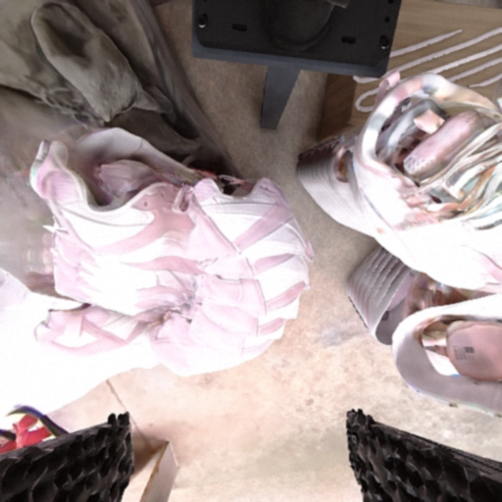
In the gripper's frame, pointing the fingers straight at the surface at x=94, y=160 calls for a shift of 158 mm to the left and 167 mm up.
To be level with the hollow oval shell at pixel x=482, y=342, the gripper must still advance 265 mm.
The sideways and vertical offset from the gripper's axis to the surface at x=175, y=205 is 71 mm to the left and 117 mm up.
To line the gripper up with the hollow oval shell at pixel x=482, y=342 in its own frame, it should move 340 mm to the right and 48 mm down.
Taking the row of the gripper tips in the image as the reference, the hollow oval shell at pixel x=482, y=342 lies above it.
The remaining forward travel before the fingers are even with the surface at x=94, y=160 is 146 mm.
